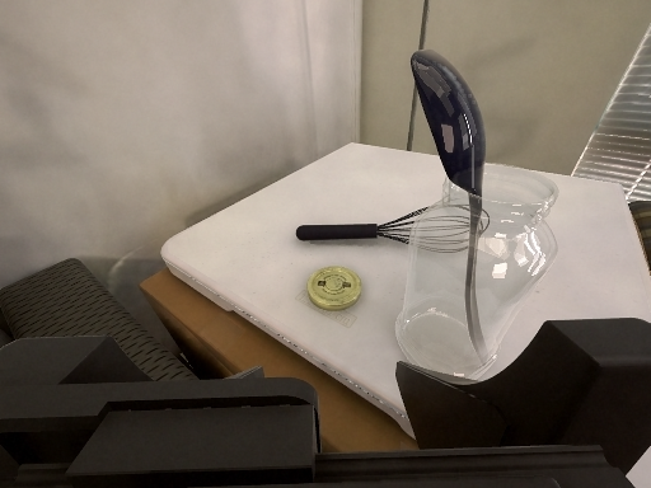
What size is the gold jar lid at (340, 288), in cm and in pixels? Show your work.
Physical size ≈ 6.3 cm
Edges: (306, 288), (360, 288)
Size in the image = 360 - 306 = 54 px
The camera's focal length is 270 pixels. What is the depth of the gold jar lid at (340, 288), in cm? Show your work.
Distance from the camera = focal length · physical size / size in the image = 270 · 6.3 / 54 = 31.5 cm
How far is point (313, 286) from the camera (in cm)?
32.4
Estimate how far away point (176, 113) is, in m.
0.579
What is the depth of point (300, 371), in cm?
29.4
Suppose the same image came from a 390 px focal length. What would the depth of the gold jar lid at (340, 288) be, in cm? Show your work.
Distance from the camera = focal length · physical size / size in the image = 390 · 6.3 / 54 = 45.5 cm
